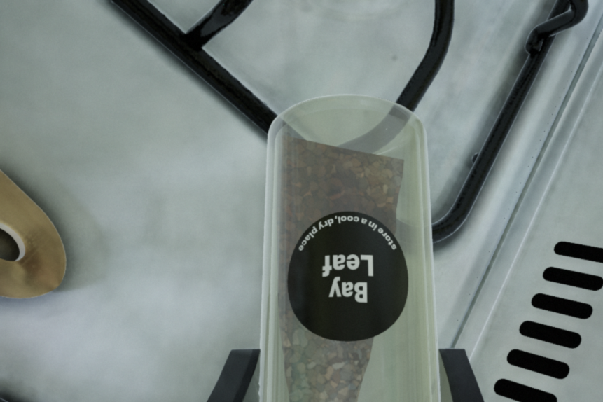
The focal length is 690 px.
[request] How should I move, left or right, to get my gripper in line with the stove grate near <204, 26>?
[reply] Left
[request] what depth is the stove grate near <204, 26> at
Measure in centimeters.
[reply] 19.1cm
